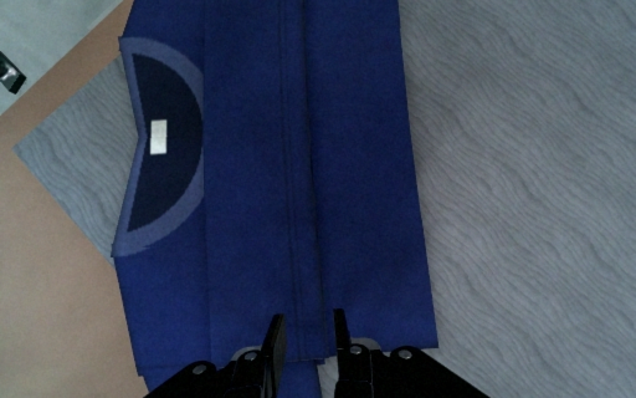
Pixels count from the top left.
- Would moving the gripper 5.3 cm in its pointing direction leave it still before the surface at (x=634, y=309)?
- Nope
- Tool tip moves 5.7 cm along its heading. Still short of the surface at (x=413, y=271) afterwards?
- Nope
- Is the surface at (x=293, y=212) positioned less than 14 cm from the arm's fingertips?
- Yep
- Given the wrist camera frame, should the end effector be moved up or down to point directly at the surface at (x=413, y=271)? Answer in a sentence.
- In the wrist camera image, pointing straight at the surface at (x=413, y=271) requires the gripper to move up.
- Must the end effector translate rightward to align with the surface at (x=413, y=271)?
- Yep
